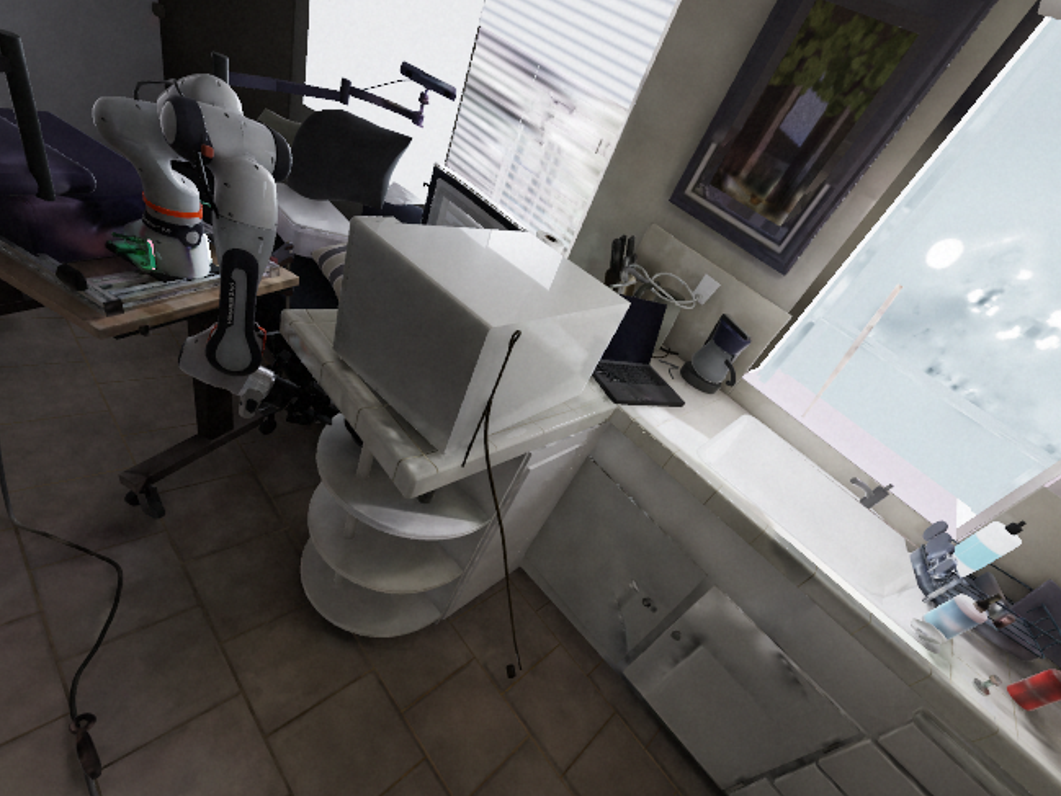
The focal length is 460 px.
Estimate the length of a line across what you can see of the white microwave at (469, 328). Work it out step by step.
True size ≈ 58.6 cm
Edges: (348, 237), (565, 400)
Size in the image = √((565 − 348)² + (400 − 237)²) = 271 px
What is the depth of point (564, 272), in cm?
109.4
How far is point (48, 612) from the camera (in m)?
1.234
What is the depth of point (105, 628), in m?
1.250
